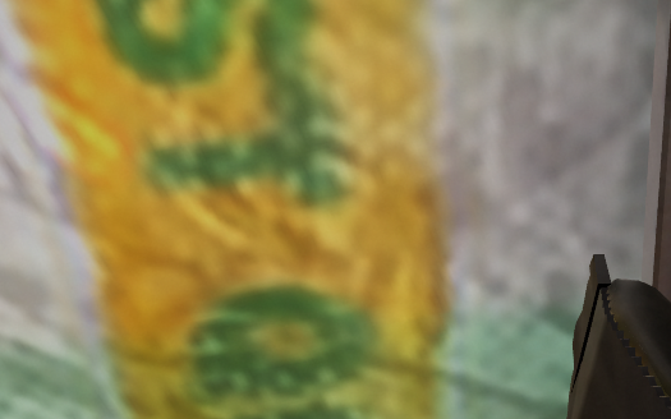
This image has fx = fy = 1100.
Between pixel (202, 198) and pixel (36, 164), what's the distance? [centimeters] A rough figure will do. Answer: ~2cm
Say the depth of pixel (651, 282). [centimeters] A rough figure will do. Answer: ~13cm
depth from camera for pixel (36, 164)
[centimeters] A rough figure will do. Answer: ~12cm
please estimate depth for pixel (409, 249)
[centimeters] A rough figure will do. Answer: ~13cm
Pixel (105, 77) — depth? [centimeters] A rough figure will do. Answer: ~11cm
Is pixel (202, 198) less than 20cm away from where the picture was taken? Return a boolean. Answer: true
